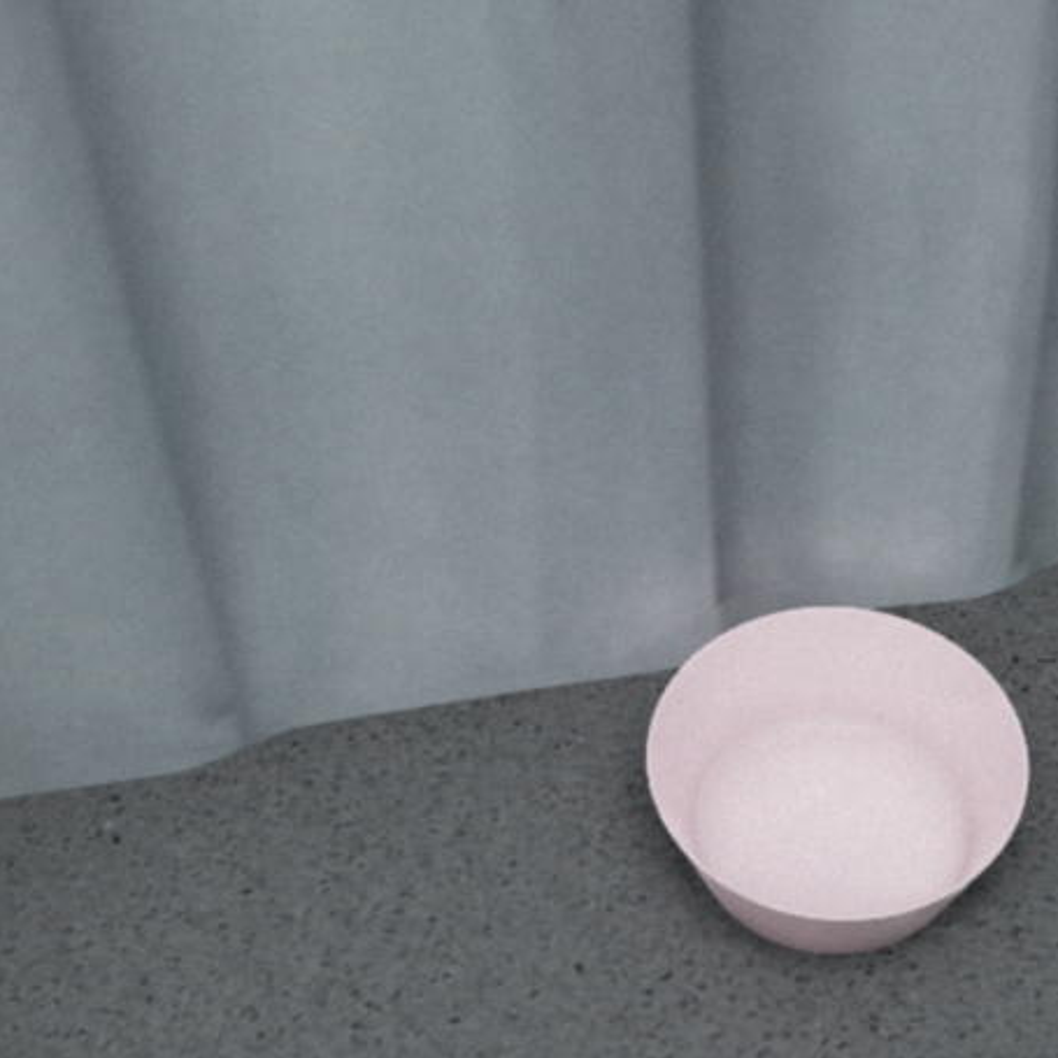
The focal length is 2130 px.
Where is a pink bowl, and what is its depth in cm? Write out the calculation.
Location: (831, 817)
Opposite edges: (709, 643), (958, 892)
Span in the image = sqrt((958 - 709)^2 + (892 - 643)^2) = 352 px
Real span ≈ 11.0 cm
Distance from the camera = focal length * real span / span in the image = 2130 * 11.0 / 352 = 66.6 cm
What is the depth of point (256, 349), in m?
0.614
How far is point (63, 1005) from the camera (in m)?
0.642
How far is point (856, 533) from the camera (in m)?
0.714
